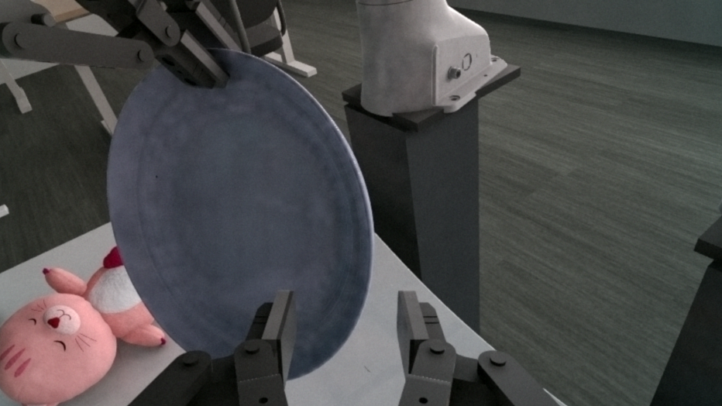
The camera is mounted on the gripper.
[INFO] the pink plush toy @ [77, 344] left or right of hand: left
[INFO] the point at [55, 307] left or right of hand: left
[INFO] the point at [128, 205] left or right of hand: left
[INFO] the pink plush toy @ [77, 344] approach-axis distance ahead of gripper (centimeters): 23.8
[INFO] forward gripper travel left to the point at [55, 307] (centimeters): 25.8
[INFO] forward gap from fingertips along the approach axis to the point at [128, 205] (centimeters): 13.2
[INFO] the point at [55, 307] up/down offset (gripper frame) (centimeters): 15.2 down
